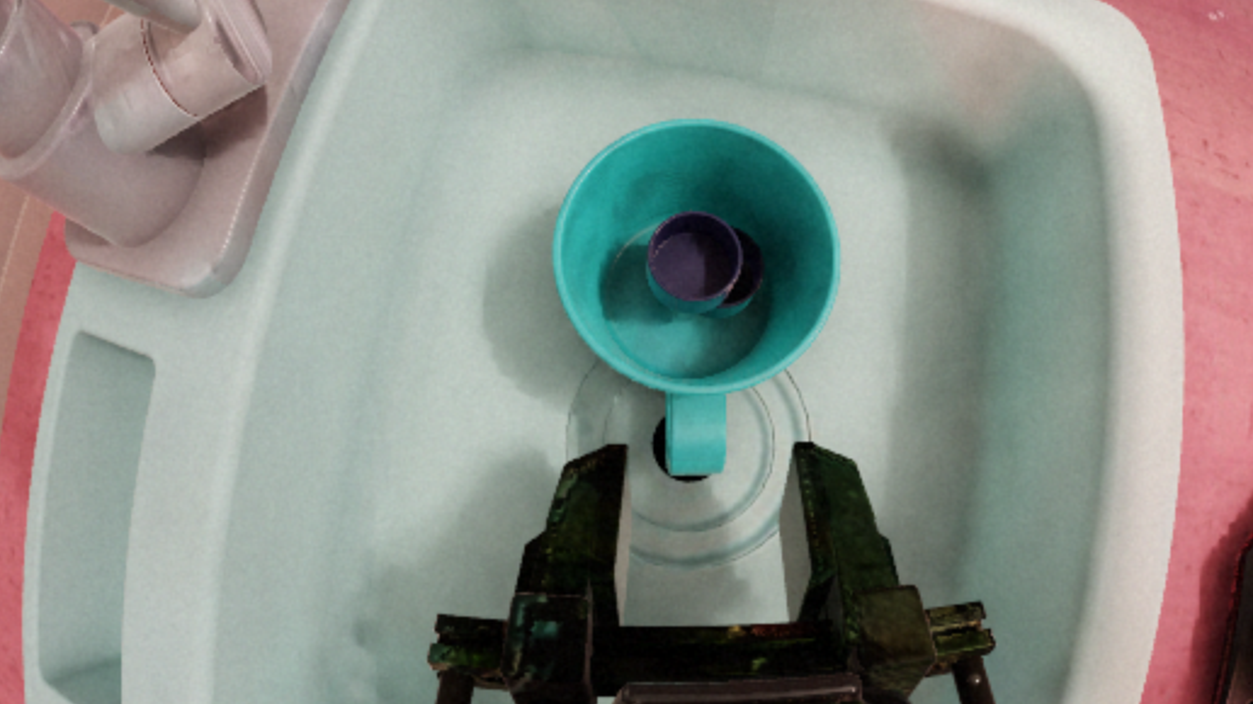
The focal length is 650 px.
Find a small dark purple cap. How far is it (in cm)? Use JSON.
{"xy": [698, 243], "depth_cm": 16.3}
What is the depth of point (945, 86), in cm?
16.8
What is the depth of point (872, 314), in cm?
18.1
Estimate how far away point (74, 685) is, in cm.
10.0
